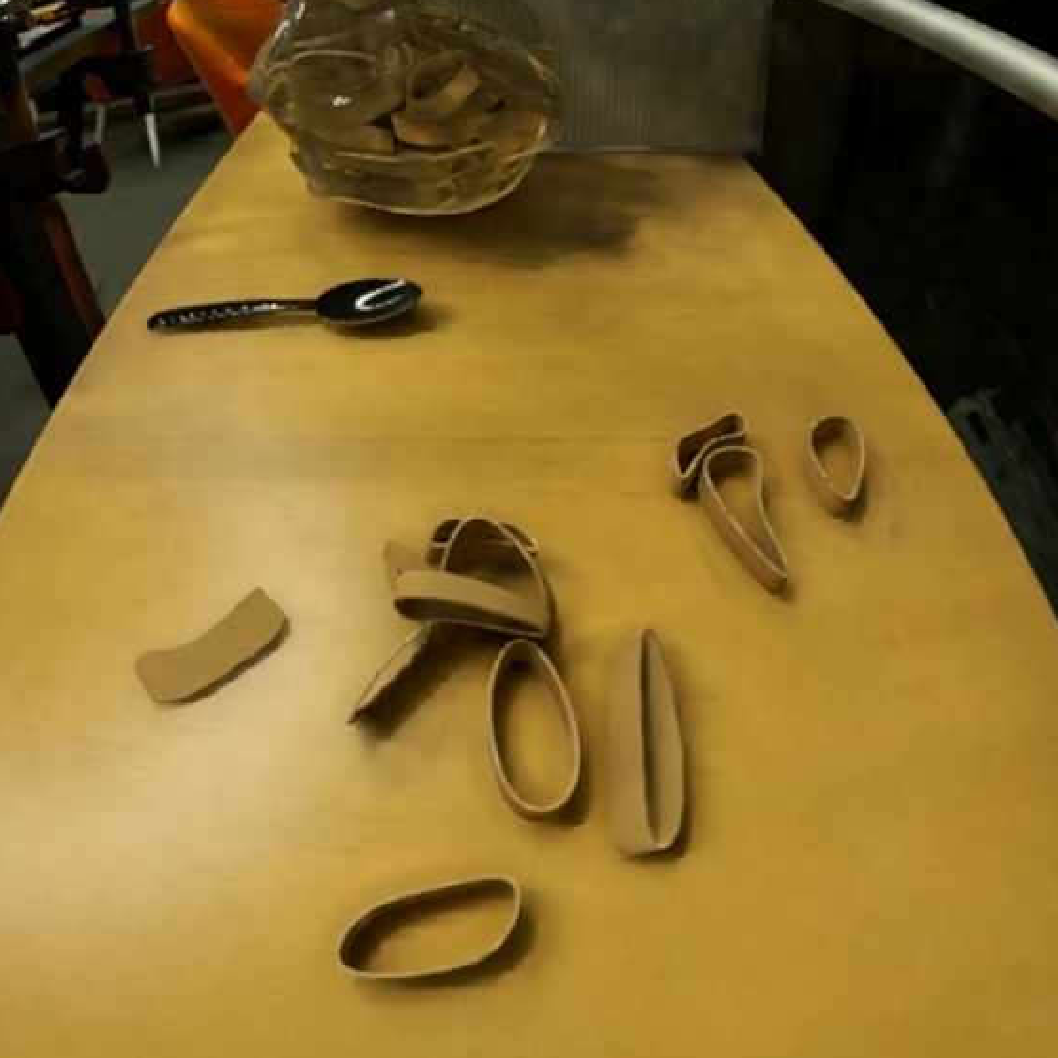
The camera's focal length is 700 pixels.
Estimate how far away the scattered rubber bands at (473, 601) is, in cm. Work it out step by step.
Physical size ≈ 4.8 cm
Edges: (394, 593), (547, 610)
Size in pixels = √((547 - 394)² + (610 - 593)²) = 154 px
Distance from the camera = focal length × physical size / size in pixels = 700 × 4.8 / 154 = 21.8 cm
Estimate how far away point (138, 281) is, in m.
0.405
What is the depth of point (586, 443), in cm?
28.8
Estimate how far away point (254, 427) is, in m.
0.301
